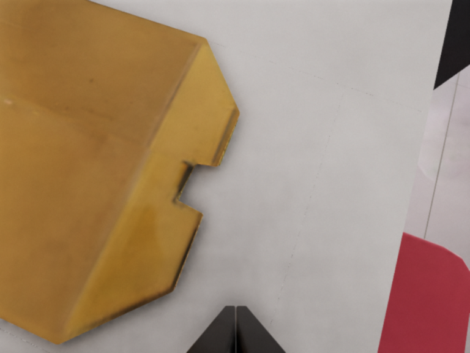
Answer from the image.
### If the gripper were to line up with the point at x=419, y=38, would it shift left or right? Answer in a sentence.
To bring the tool in line with the point at x=419, y=38, nudge it right.

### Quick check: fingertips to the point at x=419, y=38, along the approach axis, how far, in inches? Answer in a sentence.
The approach depth from the fingertips to the point at x=419, y=38 is about 2.2in.

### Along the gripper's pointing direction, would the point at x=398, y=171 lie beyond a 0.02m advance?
Yes

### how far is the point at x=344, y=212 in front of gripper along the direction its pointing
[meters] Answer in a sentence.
The remaining forward travel before the fingers are even with the point at x=344, y=212 is 0.028m.

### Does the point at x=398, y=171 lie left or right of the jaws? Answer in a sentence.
The lateral correction needed for the point at x=398, y=171 is to the right.

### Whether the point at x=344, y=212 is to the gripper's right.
Yes

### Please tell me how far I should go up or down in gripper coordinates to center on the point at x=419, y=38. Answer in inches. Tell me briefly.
It's 5.6in up in the gripper's frame.

